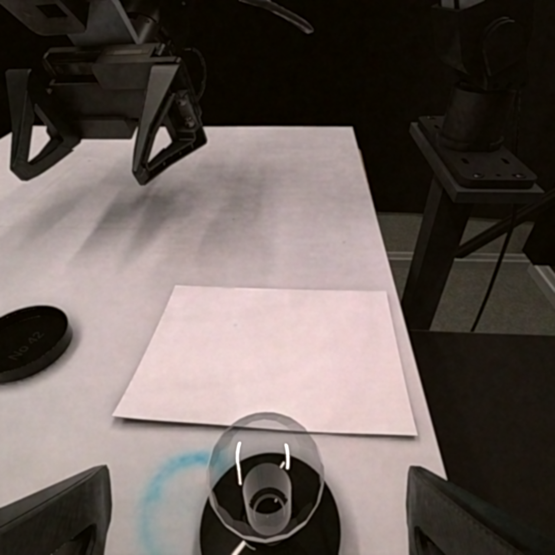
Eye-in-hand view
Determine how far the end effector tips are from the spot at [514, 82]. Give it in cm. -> around 42.0 cm
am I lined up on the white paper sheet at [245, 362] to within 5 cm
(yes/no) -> yes
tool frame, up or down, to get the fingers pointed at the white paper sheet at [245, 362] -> down
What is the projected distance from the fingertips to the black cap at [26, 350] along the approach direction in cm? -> around 13.4 cm
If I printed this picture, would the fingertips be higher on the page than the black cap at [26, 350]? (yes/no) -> no
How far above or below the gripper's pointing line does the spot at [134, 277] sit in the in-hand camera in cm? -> up: 2.1 cm
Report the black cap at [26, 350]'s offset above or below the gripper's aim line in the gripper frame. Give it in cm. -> down: 1.4 cm
